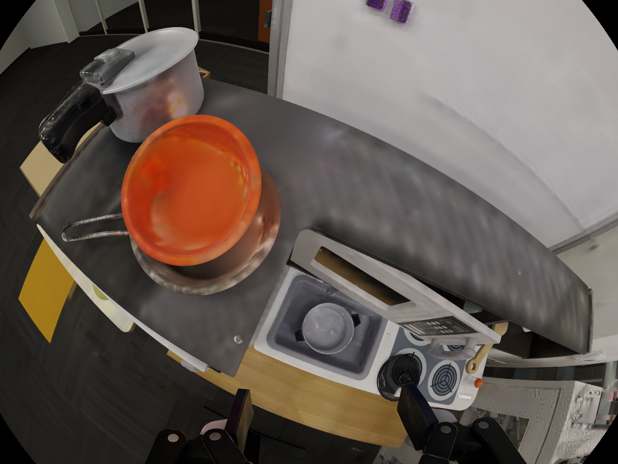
Estimate the distance between the camera and the dark pot lid located at (390, 391). A rough figure will do. Reply in plain English.
=> The dark pot lid located at (390, 391) sits about 19 inches away.
farther from camera: the wooden spoon located at (475, 361) or the grey pot located at (328, 326)? Reply in plain English.
=> I think the grey pot.
farther from camera: the point at (340, 342) than the point at (159, 47)? (Y/N)
=> Y
